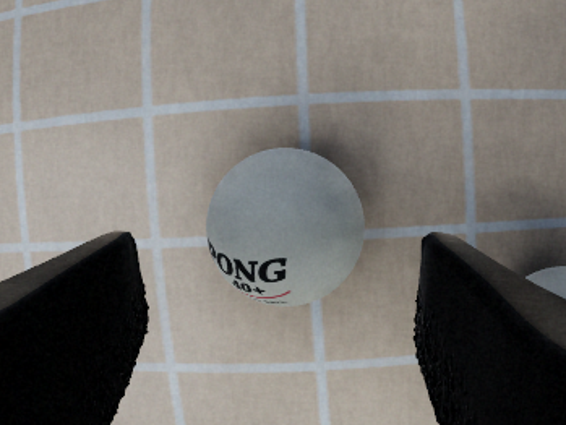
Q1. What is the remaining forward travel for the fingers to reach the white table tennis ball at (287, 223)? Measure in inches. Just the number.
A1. 0.5

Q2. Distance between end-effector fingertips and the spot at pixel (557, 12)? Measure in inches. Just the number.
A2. 4.7

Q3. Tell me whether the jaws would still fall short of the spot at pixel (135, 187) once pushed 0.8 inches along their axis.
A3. Yes

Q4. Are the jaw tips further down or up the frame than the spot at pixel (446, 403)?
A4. Up

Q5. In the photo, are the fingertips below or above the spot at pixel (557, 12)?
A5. Below

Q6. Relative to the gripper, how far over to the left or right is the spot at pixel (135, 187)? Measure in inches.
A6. left by 1.9

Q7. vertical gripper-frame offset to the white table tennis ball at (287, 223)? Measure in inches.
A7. up by 0.2

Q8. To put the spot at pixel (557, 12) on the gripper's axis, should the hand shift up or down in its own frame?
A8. up

